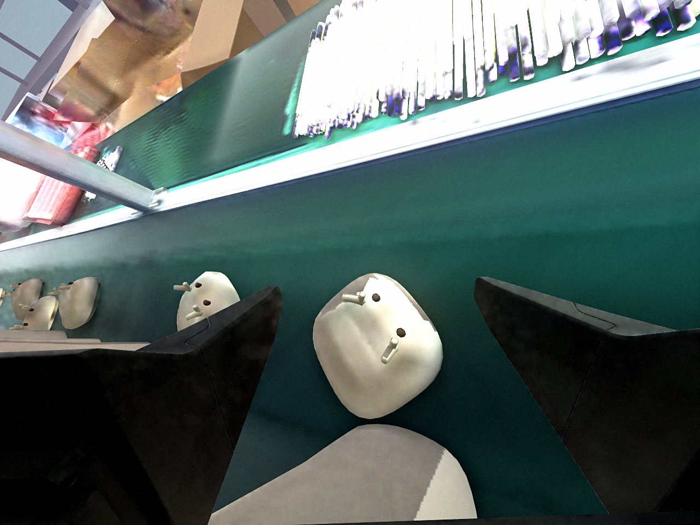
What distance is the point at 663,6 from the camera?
0.181m

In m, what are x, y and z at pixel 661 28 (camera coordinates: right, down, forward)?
(0.223, -0.167, 0.182)

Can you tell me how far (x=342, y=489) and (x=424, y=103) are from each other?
316 mm

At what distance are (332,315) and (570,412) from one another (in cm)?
16.3

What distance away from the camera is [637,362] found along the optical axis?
2.08 inches

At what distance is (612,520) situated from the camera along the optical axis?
36 mm

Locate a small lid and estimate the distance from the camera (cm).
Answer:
[388, 366], 17.5 cm

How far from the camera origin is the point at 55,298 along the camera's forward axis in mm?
600

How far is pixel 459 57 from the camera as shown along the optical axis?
0.246m

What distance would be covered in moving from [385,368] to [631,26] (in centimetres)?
31.1

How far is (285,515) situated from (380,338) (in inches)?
4.22

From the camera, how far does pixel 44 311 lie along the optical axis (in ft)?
1.886

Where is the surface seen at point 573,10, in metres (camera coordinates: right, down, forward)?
(0.177, -0.200, 0.201)

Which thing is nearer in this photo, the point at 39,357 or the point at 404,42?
the point at 39,357

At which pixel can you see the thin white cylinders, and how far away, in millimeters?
[334,71], 321 millimeters

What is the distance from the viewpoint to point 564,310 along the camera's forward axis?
7.0 cm

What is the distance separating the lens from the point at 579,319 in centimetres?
6.5

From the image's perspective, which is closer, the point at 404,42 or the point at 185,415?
the point at 185,415

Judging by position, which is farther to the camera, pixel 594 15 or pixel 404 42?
pixel 404 42
